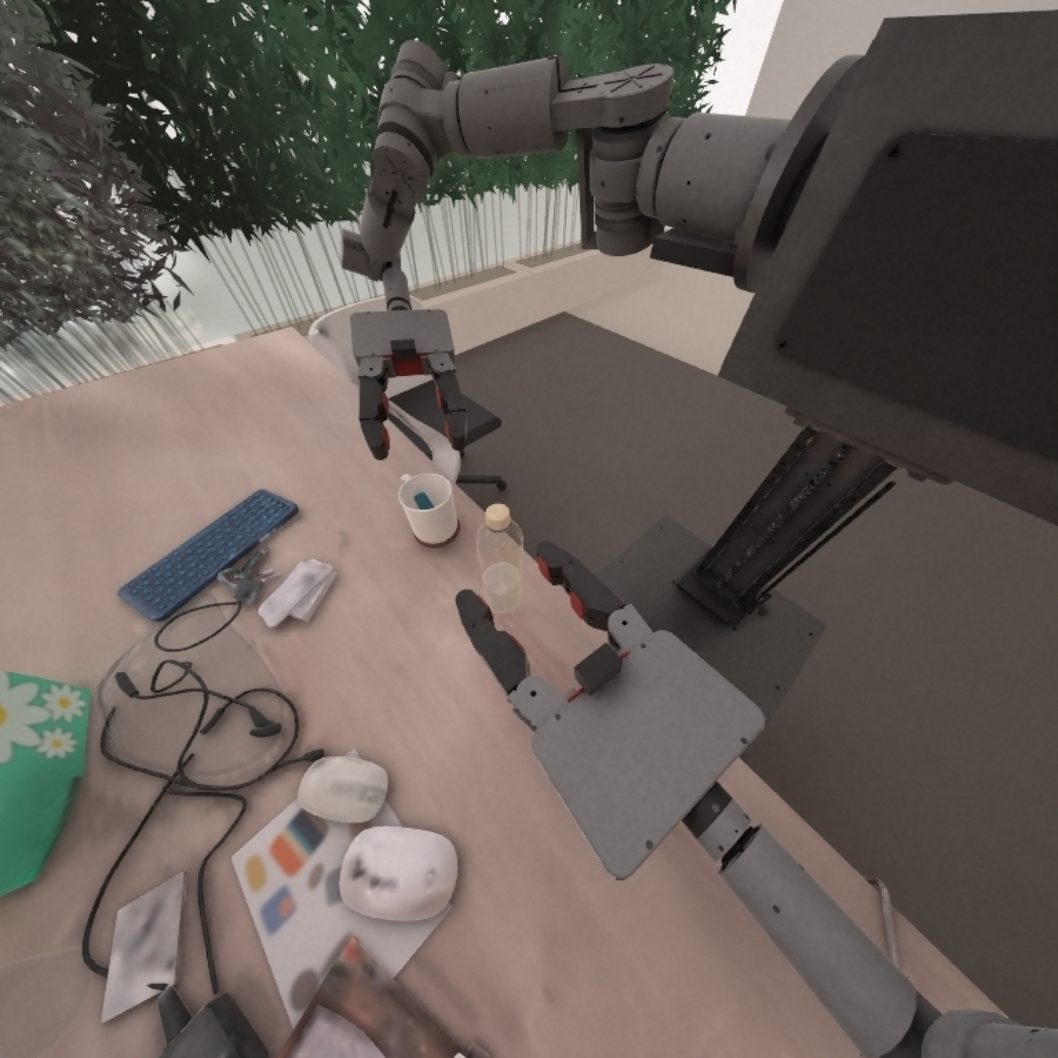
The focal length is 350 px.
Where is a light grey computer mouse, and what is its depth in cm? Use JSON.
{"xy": [356, 794], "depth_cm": 40.3}
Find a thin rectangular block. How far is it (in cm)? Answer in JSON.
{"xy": [137, 936], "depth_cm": 35.1}
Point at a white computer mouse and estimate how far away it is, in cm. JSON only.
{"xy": [400, 854], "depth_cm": 37.1}
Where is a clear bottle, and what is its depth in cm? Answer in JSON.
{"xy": [504, 583], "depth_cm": 48.9}
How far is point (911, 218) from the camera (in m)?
0.26
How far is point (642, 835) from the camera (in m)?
0.25
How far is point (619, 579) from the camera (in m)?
1.01
